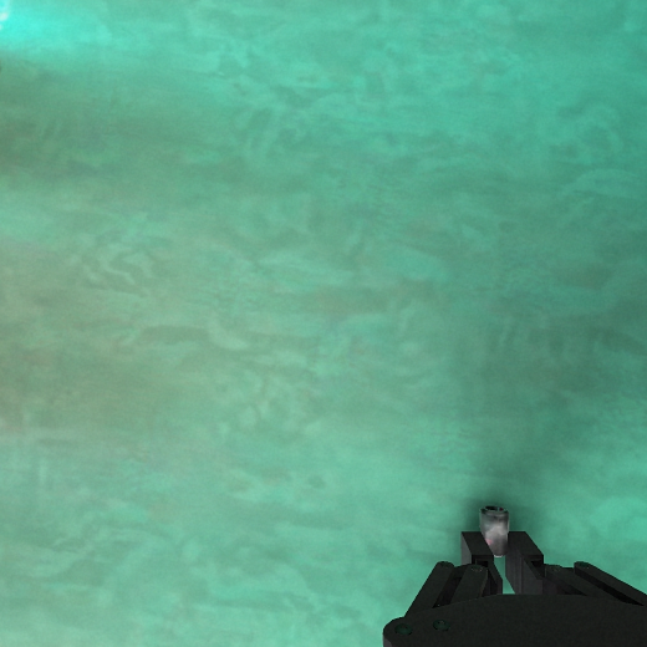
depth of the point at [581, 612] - 12.2 centimeters
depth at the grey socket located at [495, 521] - 17.4 centimeters
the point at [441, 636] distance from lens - 11.6 centimeters
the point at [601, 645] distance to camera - 10.9 centimeters
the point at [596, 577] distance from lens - 14.4 centimeters
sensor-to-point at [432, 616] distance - 12.4 centimeters
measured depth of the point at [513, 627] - 11.7 centimeters
